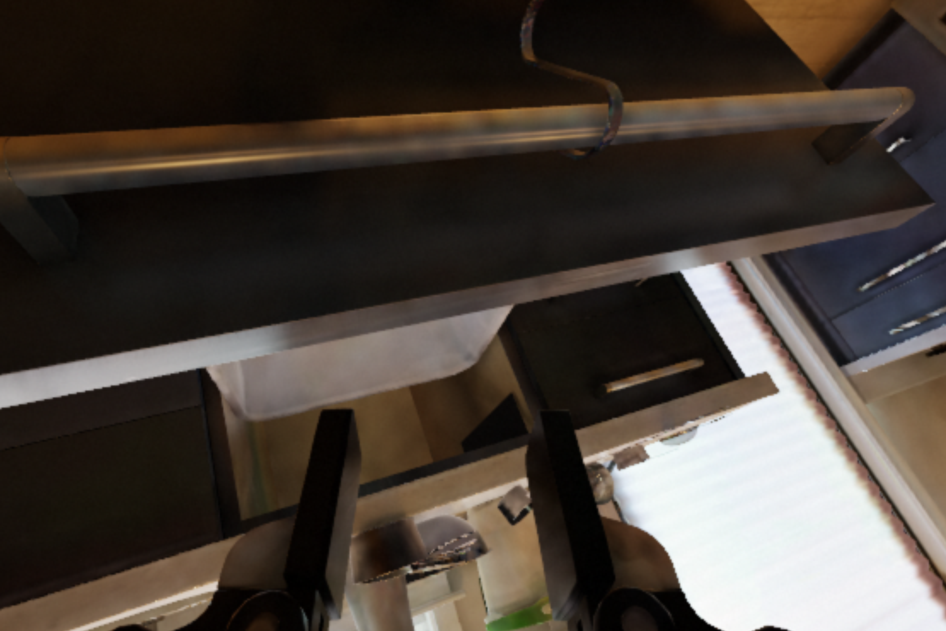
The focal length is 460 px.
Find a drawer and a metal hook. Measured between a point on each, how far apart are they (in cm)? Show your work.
Drawer: pixel (902, 321), depth ≈ 142.0 cm
Metal hook: pixel (617, 115), depth ≈ 14.5 cm
Gap in the image plane ≈ 139.6 cm
Depth gap = 142.0 − 14.5 = 127.5 cm
Straight-line distance = √(gap in the image plane² + depth gap²) = √(139.6² + 127.5²) = 189.1 cm
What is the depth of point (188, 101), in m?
0.16
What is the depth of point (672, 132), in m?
0.16
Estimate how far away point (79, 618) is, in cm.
42.0
